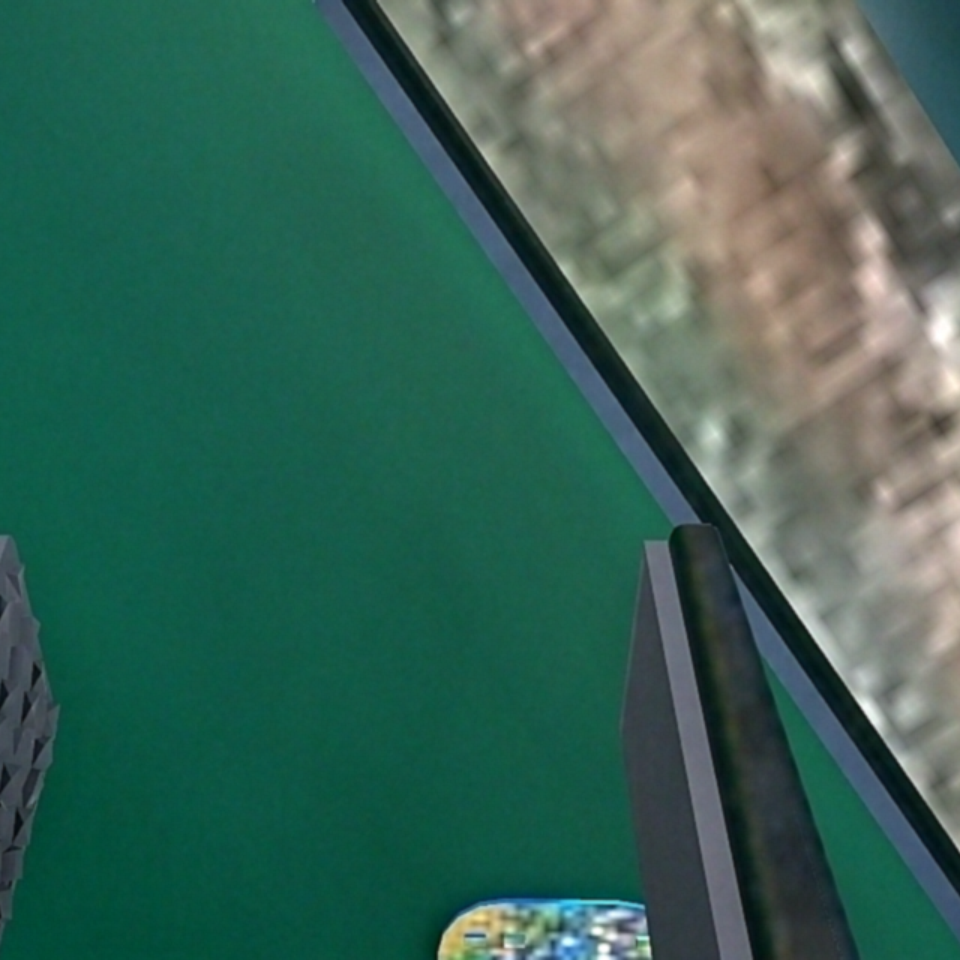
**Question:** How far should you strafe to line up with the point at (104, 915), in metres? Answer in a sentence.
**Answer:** Taken left-right from the claw, the point at (104, 915) is located 0.041 m to the left.

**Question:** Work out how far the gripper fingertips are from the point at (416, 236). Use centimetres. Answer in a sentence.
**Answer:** The Euclidean distance from the gripper fingertips to the point at (416, 236) is 8.3 cm.

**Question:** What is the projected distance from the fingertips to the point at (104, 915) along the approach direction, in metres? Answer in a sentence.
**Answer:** In the gripper's forward direction, the gap from the tips to the point at (104, 915) measures 0.034 m.

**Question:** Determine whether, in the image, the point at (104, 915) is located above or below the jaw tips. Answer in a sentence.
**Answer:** The point at (104, 915) appears below the jaw tips in the image.

